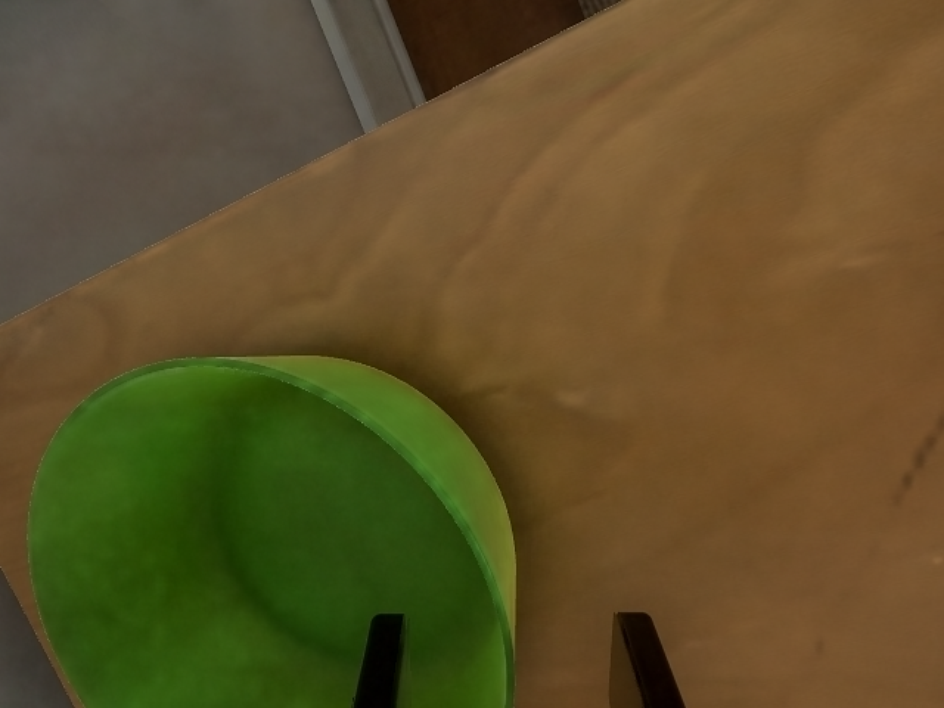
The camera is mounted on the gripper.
**How should the TCP move, along its own three axes, to reach point (550,434) in millimetres? Format: JSON Positive means right and up and forward.**
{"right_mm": 12, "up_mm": 29, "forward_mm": 41}

**What's the left-right and up-down distance between where the gripper is pointing and point (890,248) in millimetres? Format: JSON Use signs: + is right and up.**
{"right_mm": 75, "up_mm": 76}

**remaining gripper advance to point (40,130) in millimetres? Format: JSON**
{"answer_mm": 286}

**how do i move the hand so it points straight at point (40,130), left/right and up/down
I need it in millimetres. Format: JSON Positive means right and up.**
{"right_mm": -240, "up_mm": 105}

**How far forward must the end effector still travel before its fingertips come level with point (890,248) in millimetres? Format: JSON**
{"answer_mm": 21}

